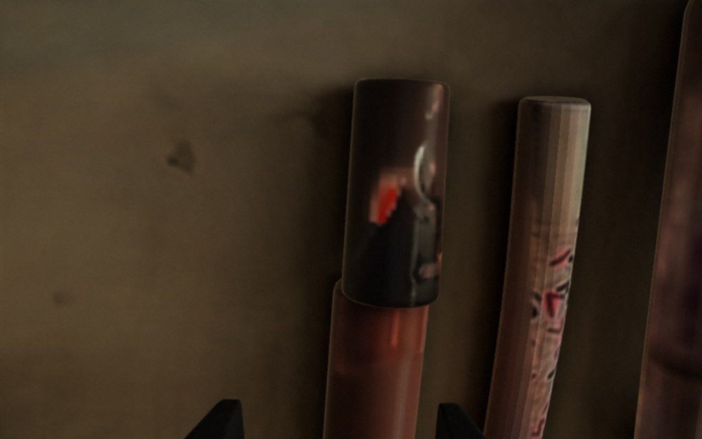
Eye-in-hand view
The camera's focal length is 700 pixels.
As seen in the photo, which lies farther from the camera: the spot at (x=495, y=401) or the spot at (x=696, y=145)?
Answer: the spot at (x=495, y=401)
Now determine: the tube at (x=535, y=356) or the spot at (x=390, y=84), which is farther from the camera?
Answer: the tube at (x=535, y=356)
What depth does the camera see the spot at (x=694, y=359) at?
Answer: 5.5 in
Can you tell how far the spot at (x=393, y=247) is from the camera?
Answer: 5.0 in
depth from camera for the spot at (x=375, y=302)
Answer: 5.1 in
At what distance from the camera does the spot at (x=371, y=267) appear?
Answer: 5.1 in
